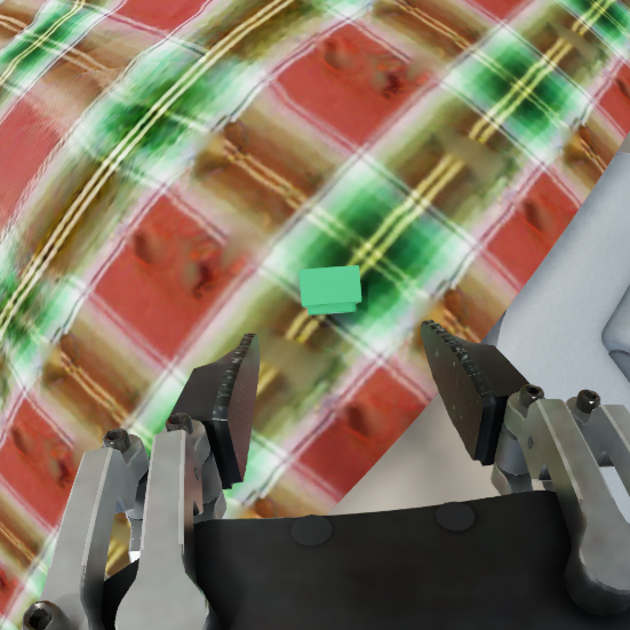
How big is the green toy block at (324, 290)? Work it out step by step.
Actual span ≈ 2.9 cm
Edges: (300, 292), (361, 288)
Span in the image = √((361 − 300)² + (292 − 288)²) = 61 px
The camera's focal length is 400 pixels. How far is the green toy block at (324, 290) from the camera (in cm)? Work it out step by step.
Depth = focal length × actual span ÷ span in the image = 400 × 2.9 ÷ 61 = 19.0 cm
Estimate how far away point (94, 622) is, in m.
0.034
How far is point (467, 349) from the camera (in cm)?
10.4
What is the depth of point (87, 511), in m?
0.048
